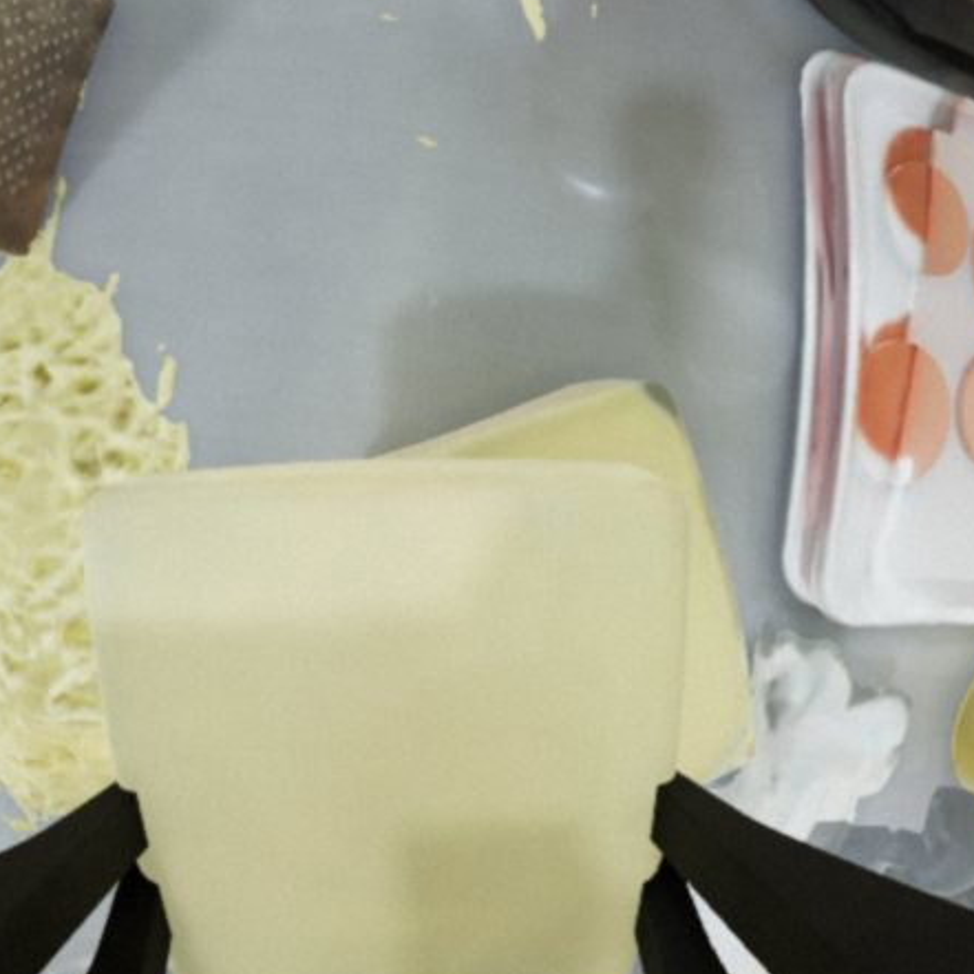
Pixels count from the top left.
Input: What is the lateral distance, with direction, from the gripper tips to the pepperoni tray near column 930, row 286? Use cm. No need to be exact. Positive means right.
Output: 19
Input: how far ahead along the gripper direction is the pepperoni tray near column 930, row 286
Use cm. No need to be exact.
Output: 12
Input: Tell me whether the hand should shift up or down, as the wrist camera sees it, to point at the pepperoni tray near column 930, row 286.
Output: up
